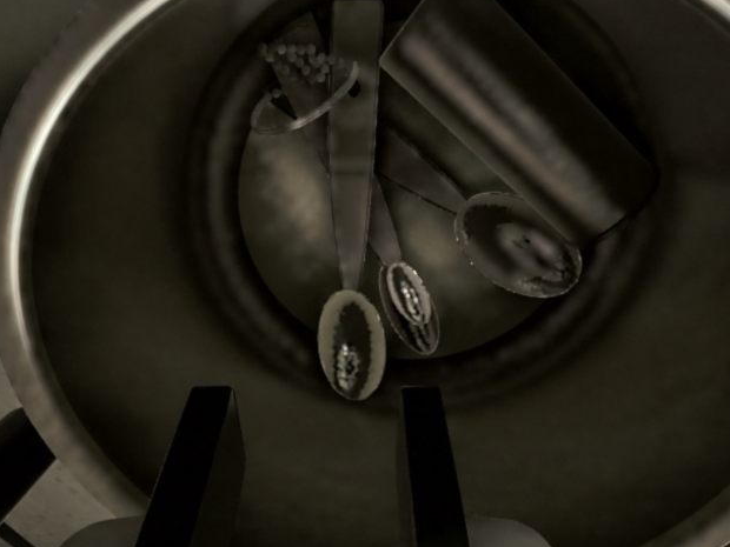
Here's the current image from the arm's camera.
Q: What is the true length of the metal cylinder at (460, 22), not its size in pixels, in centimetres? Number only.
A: 8.3
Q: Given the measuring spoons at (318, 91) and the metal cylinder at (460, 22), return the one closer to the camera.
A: metal cylinder
